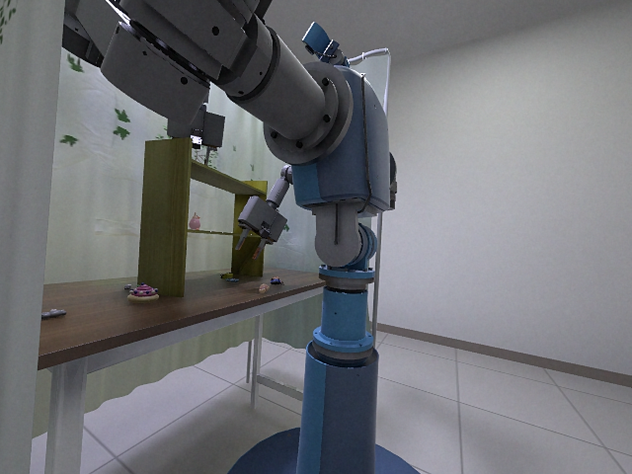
The distance between the camera and the pink toy at [143, 295] comes out to 0.52 m.
Comparing point [286, 388] with point [446, 389], the object at greater depth is point [446, 389].
Measured from the camera, point [211, 306] is 0.54 m away.
